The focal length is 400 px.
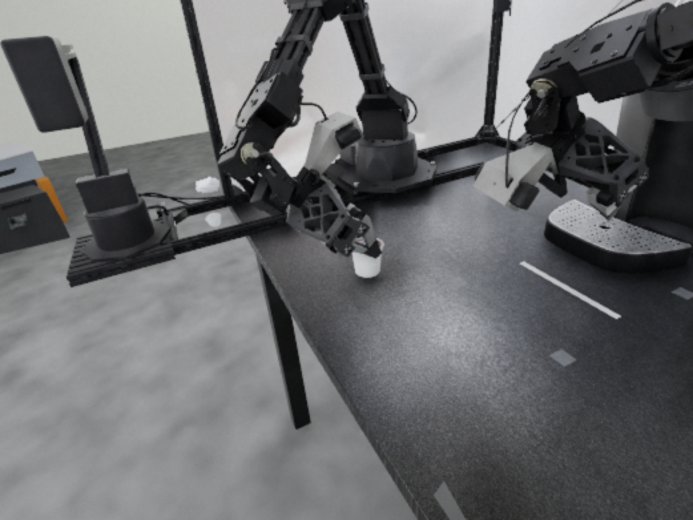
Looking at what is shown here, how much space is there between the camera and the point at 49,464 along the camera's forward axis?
4.002 feet

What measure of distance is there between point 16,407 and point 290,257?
1.379 metres

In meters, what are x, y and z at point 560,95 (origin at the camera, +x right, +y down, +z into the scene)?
(0.218, -0.168, 0.404)

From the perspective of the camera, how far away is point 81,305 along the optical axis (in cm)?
191.5

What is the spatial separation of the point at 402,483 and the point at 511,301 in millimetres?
283

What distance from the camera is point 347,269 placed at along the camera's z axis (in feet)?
2.063

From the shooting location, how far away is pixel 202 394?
140.1 cm

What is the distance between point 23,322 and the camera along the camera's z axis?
6.018 feet

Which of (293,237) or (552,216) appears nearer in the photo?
(552,216)

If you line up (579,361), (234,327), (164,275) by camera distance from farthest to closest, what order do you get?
1. (164,275)
2. (234,327)
3. (579,361)

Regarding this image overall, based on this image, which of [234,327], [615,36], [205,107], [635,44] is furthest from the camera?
[234,327]

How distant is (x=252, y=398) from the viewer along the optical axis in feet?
4.496

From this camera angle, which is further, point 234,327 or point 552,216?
point 234,327

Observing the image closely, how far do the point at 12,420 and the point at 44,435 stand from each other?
0.164m

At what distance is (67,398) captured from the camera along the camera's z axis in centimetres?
143.3

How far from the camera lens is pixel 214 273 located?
6.782ft

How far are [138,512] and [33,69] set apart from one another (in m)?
1.098

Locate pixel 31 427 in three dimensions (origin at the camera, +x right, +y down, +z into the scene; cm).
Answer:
(-102.6, 54.3, 133.9)

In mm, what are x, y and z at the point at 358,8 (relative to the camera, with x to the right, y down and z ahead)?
(19, -395, 616)

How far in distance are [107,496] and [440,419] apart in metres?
1.150

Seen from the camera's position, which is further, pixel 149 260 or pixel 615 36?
pixel 149 260

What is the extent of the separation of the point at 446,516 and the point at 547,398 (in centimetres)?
15.8

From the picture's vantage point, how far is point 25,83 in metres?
0.440
